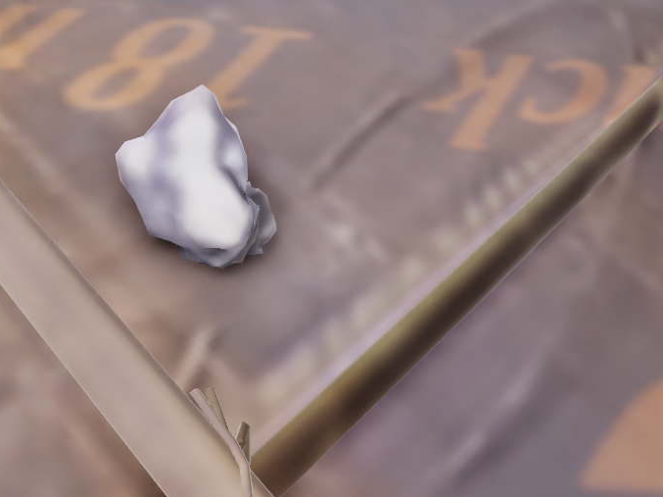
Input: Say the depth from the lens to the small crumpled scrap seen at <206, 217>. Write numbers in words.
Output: One hundred forty-four millimetres.
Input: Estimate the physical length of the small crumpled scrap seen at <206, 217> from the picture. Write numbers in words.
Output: Thirty-four millimetres.
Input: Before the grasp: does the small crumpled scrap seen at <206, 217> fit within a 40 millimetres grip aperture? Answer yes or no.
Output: Yes.
